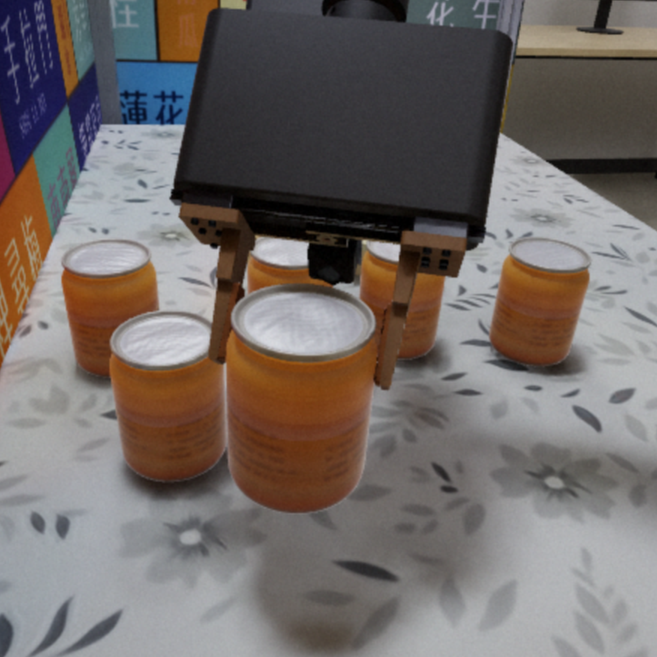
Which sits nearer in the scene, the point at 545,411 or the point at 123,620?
the point at 123,620

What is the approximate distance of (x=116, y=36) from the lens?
1112 mm

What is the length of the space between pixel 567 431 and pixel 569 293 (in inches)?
4.04

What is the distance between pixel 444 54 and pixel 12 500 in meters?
0.336

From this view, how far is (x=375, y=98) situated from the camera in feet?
0.946

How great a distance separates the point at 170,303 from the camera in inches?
23.35

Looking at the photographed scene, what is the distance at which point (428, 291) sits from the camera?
497 mm

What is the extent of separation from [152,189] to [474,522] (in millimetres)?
631

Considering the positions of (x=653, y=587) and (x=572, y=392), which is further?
(x=572, y=392)

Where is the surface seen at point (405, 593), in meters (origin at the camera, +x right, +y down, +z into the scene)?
(0.040, 0.138, 0.345)

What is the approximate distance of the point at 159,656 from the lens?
0.309 m

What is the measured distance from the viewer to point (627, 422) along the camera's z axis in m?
0.477

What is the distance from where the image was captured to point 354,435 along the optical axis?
285 millimetres

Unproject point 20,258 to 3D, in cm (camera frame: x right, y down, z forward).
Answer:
(-27.2, -6.1, 57.9)

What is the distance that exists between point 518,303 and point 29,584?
37.5cm

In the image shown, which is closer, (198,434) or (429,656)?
(429,656)

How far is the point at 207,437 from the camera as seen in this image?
0.393 metres
